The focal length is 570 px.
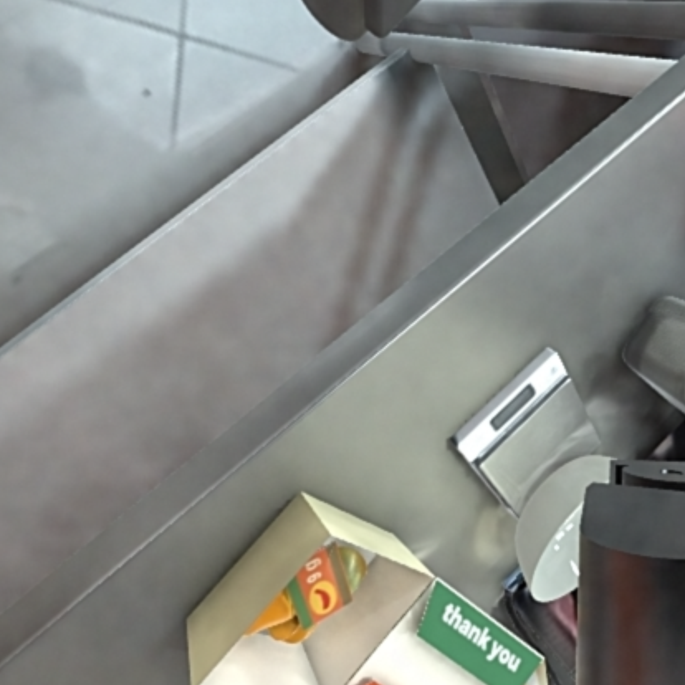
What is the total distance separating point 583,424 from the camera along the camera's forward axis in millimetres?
445

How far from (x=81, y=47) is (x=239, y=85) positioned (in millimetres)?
210

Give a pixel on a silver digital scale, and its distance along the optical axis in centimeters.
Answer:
(498, 445), 41.3 centimeters

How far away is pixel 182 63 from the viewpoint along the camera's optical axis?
3.211ft

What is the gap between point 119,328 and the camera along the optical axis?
91.7 cm

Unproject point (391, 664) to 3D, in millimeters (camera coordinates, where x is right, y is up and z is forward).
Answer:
(45, -225, 401)

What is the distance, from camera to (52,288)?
106.4 centimetres

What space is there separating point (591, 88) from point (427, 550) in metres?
0.500

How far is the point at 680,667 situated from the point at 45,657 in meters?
0.396

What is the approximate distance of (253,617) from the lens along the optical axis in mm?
344

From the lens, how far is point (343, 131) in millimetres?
898

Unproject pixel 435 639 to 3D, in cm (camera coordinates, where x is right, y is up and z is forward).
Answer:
(7.4, -20.5, 38.6)

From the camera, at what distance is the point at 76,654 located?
0.371m

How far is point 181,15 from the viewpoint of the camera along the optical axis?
950mm
